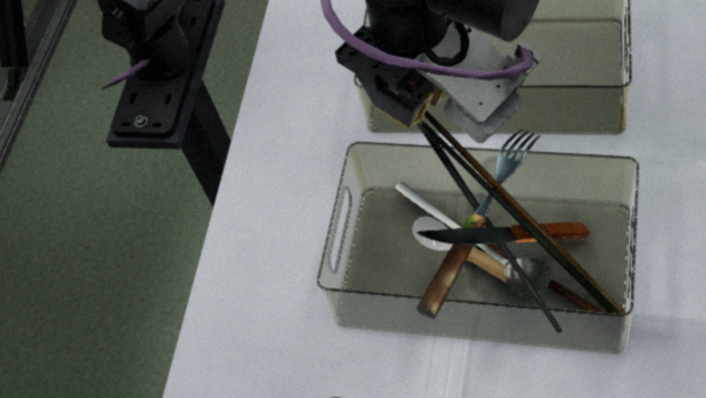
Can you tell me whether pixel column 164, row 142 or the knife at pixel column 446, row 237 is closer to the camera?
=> That would be the knife at pixel column 446, row 237.
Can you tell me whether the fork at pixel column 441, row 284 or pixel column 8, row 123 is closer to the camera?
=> That would be the fork at pixel column 441, row 284.
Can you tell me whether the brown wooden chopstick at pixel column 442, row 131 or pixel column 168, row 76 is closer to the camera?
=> That would be the brown wooden chopstick at pixel column 442, row 131.
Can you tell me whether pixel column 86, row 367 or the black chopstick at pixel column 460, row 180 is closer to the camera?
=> That would be the black chopstick at pixel column 460, row 180.
